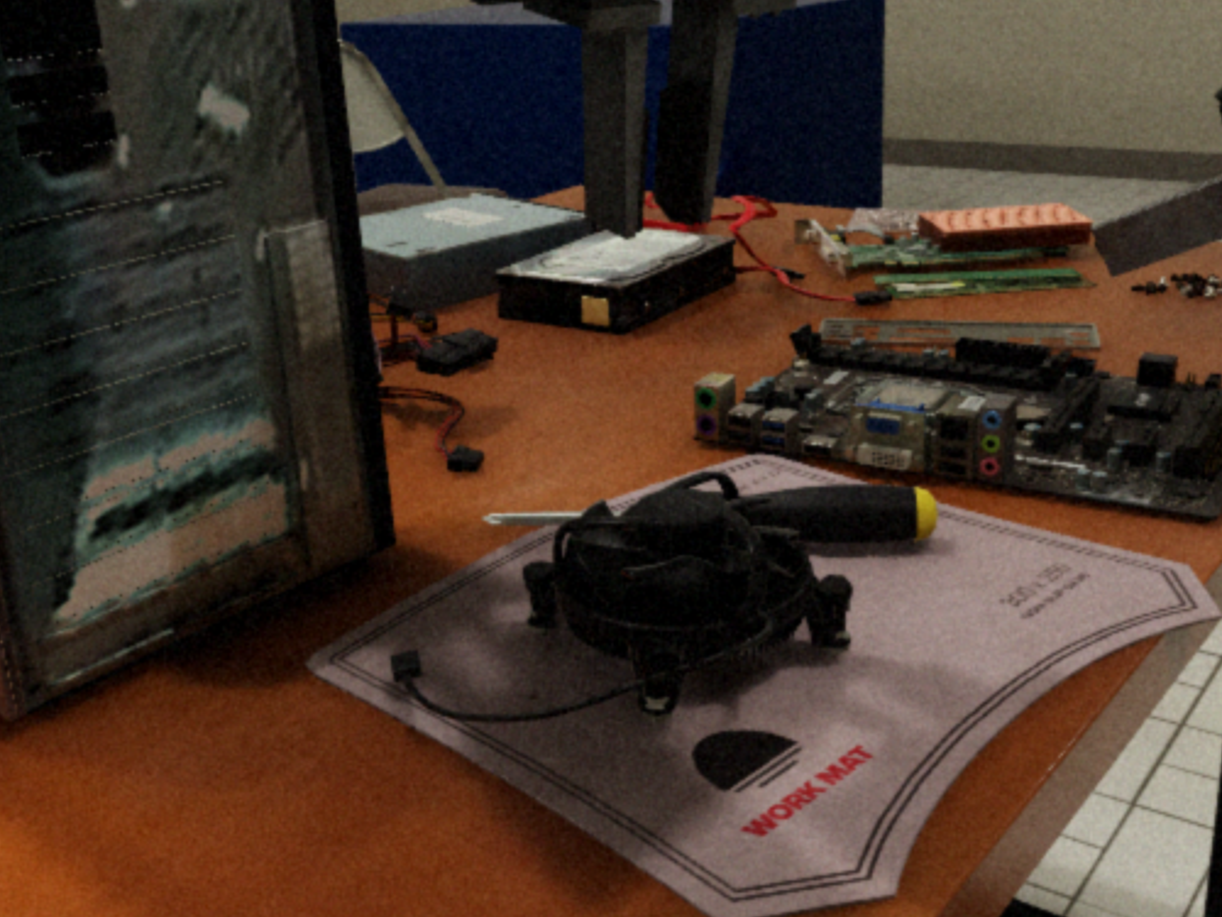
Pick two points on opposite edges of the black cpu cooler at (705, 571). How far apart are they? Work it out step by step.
True size ≈ 10.1 cm
Edges: (530, 591), (808, 560)
Size in the image = √((808 − 530)² + (591 − 560)²) = 280 px
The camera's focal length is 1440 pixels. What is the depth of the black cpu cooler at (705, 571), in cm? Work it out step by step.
Distance = focal length × true size ÷ size in the image = 1440 × 10.1 ÷ 280 = 51.9 cm
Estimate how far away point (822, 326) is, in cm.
88.9
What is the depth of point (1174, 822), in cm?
161.4
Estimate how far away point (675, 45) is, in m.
0.473
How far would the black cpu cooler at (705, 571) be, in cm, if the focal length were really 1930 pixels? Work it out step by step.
Distance = focal length × true size ÷ size in the image = 1930 × 10.1 ÷ 280 = 69.6 cm
